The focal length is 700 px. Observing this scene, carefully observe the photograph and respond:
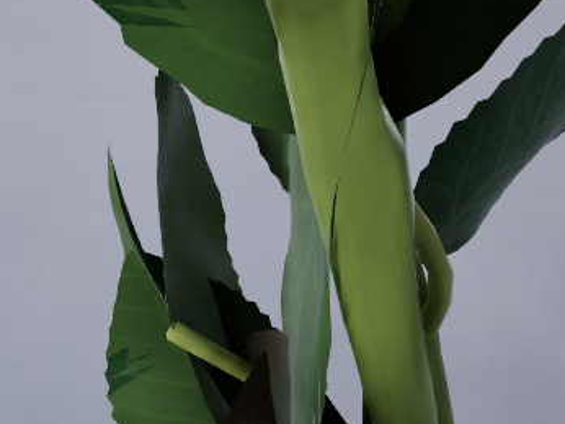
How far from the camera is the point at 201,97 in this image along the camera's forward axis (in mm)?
45

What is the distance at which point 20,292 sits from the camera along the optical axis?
2.097ft

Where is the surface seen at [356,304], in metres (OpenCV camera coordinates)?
(0.004, 0.005, 0.037)

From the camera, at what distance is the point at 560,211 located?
0.447 metres

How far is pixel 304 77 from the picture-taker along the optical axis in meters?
0.032

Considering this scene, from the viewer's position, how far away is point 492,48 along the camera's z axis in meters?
0.038

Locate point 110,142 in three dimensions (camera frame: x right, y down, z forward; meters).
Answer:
(-0.125, -0.053, 0.563)

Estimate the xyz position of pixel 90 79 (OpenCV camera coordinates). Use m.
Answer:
(-0.137, -0.098, 0.552)

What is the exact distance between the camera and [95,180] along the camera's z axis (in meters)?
0.578

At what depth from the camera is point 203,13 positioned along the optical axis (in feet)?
0.157

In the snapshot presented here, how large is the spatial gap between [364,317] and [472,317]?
482 millimetres

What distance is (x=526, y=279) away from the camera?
471mm

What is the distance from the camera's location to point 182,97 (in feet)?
0.358
